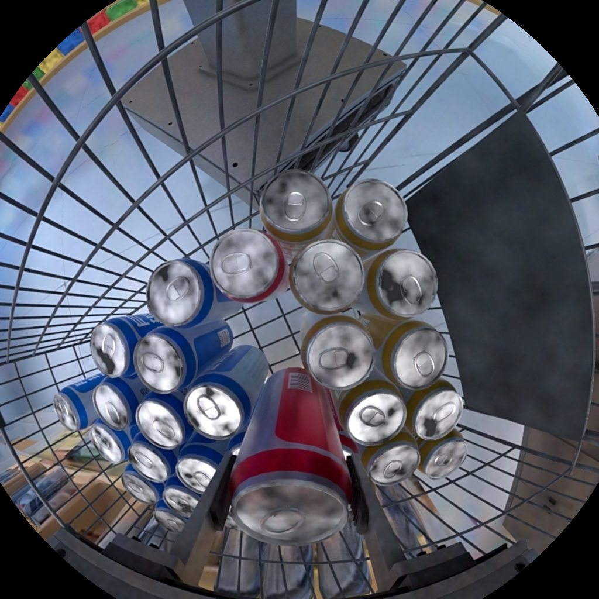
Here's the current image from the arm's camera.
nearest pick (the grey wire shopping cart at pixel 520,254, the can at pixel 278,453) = The can
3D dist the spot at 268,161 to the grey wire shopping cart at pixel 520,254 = 37 centimeters
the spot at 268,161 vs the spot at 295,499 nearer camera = The spot at 295,499
